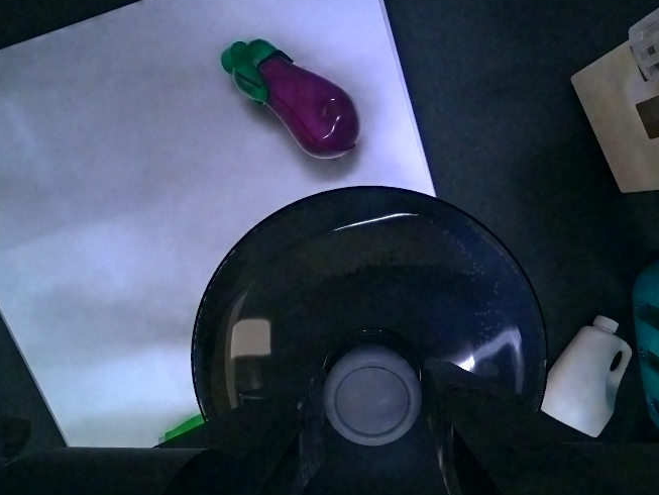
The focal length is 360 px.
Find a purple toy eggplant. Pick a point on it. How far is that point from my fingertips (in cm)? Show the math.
Where the fingertips would meet: at (374, 383), depth ≈ 10.9 cm
Purple toy eggplant: at (298, 98), depth ≈ 17.8 cm
Ahead = object depth − fingertip depth = 17.8 − 10.9 = 6.9 cm
Right of the fingertips ≈ -3.6 cm
Down from the fingertips ≈ -11.9 cm
Total distance = √(ahead² + right² + down²) = √(6.9² + (-3.6)² + (-11.9)²) = 14.2 cm
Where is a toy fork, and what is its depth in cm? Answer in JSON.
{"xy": [645, 63], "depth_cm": 13.2}
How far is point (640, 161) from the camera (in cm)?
18.7
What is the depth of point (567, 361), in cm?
21.8
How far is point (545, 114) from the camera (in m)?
0.211
